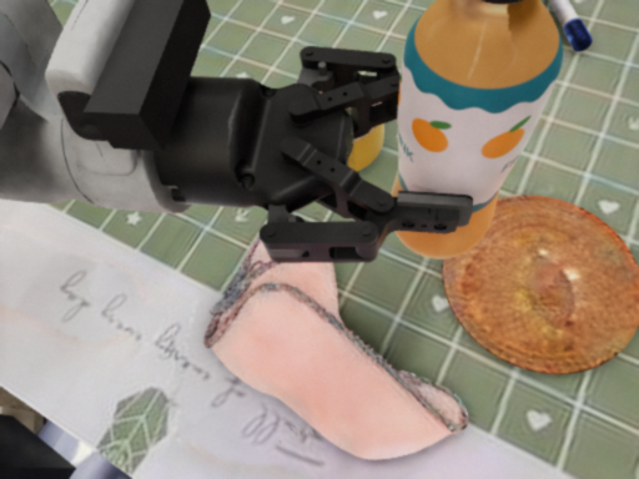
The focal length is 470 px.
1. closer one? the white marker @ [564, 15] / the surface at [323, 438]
Between the surface at [323, 438] and the white marker @ [564, 15], the nearer to the camera turns out to be the surface at [323, 438].
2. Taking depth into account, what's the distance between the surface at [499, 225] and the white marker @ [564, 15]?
The actual distance between the surface at [499, 225] and the white marker @ [564, 15] is close to 26.2 cm.
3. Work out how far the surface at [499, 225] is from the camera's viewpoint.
The depth of the surface at [499, 225] is 40.7 cm.
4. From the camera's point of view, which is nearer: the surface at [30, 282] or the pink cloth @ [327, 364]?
When the surface at [30, 282] and the pink cloth @ [327, 364] are compared by distance to the camera, the closer is the pink cloth @ [327, 364].
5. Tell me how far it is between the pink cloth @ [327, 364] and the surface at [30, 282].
The pink cloth @ [327, 364] and the surface at [30, 282] sit about 29.0 cm from each other.
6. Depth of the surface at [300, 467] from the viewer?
The camera is separated from the surface at [300, 467] by 34.4 cm.
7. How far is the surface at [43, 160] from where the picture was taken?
The depth of the surface at [43, 160] is 26.1 cm.
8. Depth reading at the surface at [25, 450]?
The distance between the lens and the surface at [25, 450] is 62.5 cm.
